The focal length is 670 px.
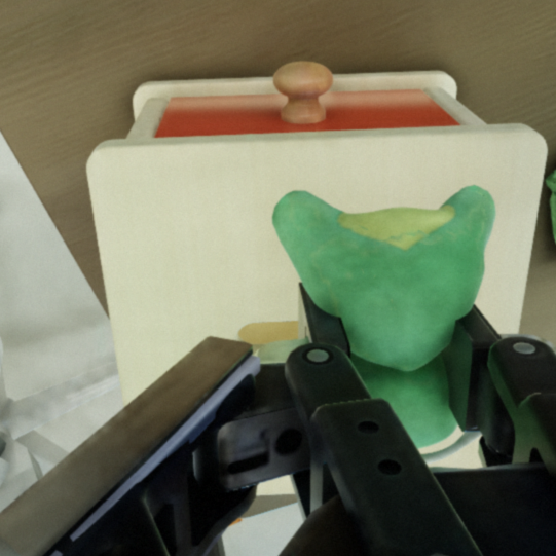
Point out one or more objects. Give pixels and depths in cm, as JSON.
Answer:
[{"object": "green doll", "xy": [394, 261], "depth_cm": 13.9}]

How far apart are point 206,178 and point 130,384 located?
0.284 feet

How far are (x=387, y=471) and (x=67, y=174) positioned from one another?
0.27 m

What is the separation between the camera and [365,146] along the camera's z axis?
0.694ft

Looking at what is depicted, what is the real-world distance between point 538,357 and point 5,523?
0.09m

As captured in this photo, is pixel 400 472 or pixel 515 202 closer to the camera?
pixel 400 472

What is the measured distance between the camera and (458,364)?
0.476 ft

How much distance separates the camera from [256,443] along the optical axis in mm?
121

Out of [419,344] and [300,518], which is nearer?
[419,344]

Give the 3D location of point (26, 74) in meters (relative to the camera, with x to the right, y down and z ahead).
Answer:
(-0.115, -0.093, 0.301)

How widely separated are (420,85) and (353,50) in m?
0.04

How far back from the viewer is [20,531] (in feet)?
0.26

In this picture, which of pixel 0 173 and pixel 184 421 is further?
pixel 0 173

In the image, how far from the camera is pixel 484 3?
297 millimetres

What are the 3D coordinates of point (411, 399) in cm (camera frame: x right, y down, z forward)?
(3.0, 2.7, 15.1)

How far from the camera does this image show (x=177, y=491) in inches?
4.05

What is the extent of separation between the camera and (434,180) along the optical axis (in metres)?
0.22

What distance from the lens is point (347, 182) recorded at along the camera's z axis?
0.22m
